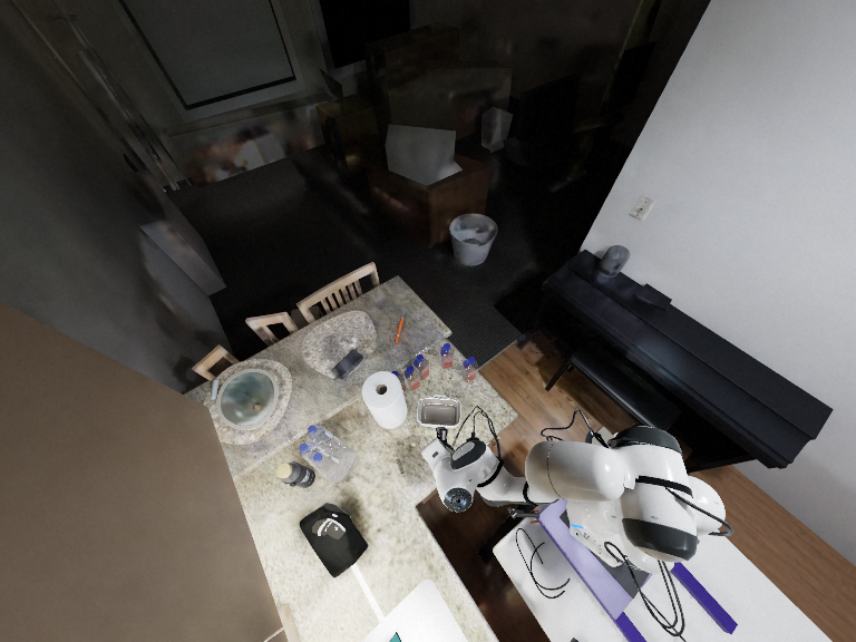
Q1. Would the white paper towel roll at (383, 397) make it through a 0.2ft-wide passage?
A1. No.

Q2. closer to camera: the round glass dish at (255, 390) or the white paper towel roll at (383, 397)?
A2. The white paper towel roll.

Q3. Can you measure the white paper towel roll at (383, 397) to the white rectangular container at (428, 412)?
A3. 1.0ft.

